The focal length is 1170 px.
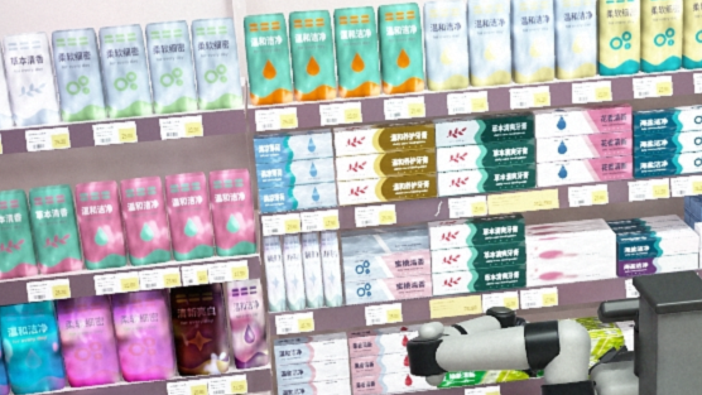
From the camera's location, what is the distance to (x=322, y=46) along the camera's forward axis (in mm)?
2498

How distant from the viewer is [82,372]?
2.67 m

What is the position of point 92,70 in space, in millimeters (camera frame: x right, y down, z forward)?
(-541, -267, 2472)

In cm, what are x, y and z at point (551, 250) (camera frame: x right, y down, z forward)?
(46.2, 12.3, 267.9)

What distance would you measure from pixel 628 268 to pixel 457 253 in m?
0.41

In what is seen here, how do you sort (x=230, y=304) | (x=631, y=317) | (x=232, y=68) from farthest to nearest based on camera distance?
(x=230, y=304), (x=232, y=68), (x=631, y=317)

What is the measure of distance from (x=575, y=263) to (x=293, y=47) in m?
0.82

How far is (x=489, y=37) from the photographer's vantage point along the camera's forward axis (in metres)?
2.53

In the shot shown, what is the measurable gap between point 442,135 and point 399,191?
157mm

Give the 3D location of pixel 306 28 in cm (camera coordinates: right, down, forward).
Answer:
(-9.5, -36.0, 249.0)

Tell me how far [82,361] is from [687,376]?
1.40 m

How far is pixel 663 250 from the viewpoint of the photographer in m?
2.70

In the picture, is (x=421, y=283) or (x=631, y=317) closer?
(x=631, y=317)

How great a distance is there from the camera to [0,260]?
2575 millimetres

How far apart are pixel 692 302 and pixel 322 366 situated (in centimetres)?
110.2

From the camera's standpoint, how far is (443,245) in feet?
8.70

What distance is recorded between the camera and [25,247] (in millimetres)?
2575

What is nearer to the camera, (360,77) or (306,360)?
(360,77)

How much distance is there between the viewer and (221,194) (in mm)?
2583

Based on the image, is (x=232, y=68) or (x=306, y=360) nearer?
(x=232, y=68)

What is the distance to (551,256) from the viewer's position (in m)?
2.68

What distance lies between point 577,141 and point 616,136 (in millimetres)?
90

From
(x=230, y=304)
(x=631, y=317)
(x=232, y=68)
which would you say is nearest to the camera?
(x=631, y=317)
